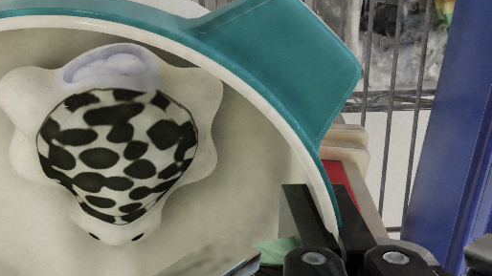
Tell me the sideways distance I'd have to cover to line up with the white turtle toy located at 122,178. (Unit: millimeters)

left by 51mm

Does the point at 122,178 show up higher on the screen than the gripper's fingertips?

yes

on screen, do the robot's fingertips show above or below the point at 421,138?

below

